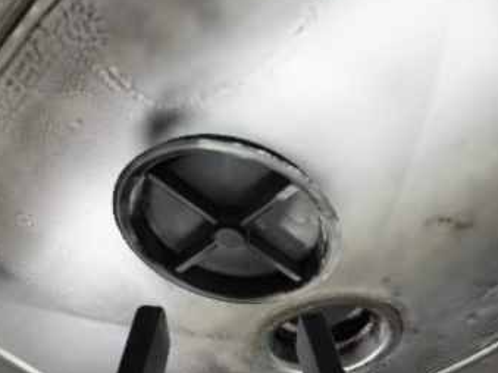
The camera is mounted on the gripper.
[INFO] the sink stopper at (175,223) distance (gripper tips): 64 mm
[INFO] the surface at (156,88) left or right of hand: left
[INFO] tool tip to the surface at (254,119): 80 mm
[INFO] side shift to align with the surface at (165,137): left by 30 mm
